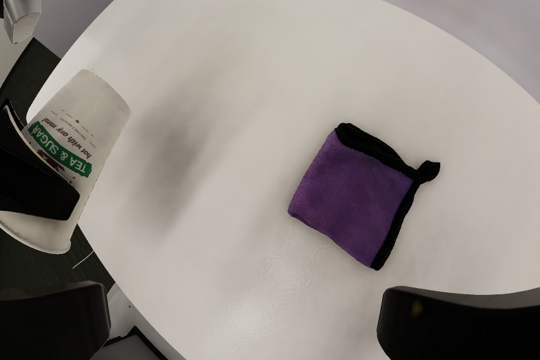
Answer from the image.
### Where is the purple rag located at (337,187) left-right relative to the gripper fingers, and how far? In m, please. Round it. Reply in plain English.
For the fingers to line up with the purple rag located at (337,187), the hand should shift 0.08 m right.

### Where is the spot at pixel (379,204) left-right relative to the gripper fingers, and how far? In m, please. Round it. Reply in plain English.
For the fingers to line up with the spot at pixel (379,204), the hand should shift 0.12 m right.

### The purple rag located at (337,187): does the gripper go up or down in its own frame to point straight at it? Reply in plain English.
In the gripper's own frame, pointing straight at the purple rag located at (337,187) requires the gripper to move up.

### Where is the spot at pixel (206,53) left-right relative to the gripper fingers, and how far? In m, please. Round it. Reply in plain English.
For the fingers to line up with the spot at pixel (206,53), the hand should shift 0.06 m left.

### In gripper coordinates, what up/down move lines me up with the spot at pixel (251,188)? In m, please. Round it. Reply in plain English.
The up/down move of the end effector in its own frame that lines it up with the spot at pixel (251,188) is 0.05 m up.

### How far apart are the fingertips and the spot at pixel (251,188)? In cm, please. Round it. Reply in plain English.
The Euclidean distance from the gripper fingertips to the spot at pixel (251,188) is 19 cm.

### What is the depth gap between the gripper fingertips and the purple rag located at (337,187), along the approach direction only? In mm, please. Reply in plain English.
The forward offset of the purple rag located at (337,187) from the gripper's fingertips along the gripper's pointing direction is 147 mm.

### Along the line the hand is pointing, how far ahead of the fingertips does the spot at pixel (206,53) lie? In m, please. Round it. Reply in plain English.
Moving straight along its axis, the tool tip reaches the level of the spot at pixel (206,53) after 0.24 m.

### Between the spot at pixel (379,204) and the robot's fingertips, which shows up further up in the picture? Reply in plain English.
In the picture, the spot at pixel (379,204) appears further up.

